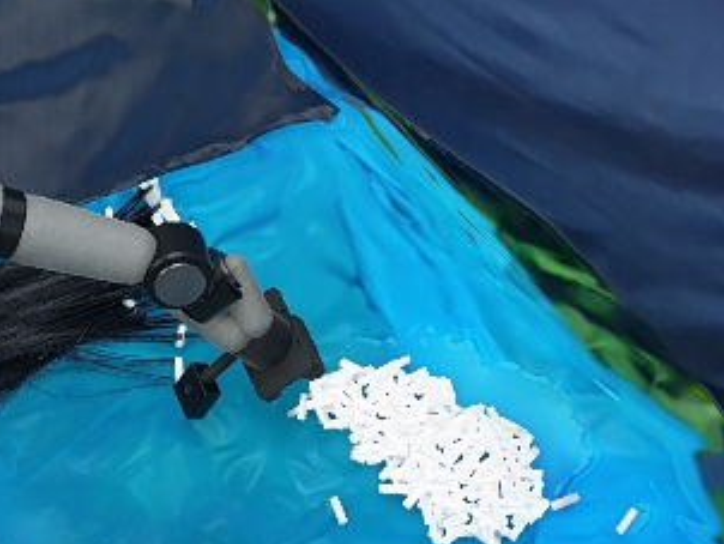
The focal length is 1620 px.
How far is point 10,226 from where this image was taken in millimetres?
1371

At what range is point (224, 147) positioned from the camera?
1.879m

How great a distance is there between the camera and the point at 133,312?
1.745m

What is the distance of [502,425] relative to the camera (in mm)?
1673

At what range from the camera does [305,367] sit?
5.105 feet

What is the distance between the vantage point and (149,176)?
1.853m

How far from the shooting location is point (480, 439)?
164.4 centimetres

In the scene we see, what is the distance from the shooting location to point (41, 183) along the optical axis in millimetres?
1839

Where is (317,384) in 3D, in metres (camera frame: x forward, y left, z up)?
(1.678, 0.046, -0.117)

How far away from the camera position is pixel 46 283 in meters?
1.758
